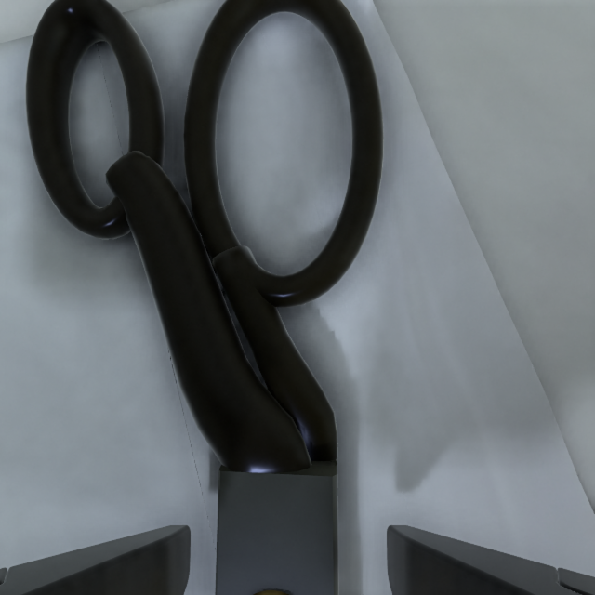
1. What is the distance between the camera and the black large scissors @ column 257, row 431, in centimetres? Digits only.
7.4
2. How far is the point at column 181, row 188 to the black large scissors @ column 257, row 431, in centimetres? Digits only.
6.4
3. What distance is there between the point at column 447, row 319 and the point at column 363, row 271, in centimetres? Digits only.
2.4
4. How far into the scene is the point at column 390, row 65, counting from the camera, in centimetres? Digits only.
10.0
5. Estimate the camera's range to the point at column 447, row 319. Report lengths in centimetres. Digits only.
9.3
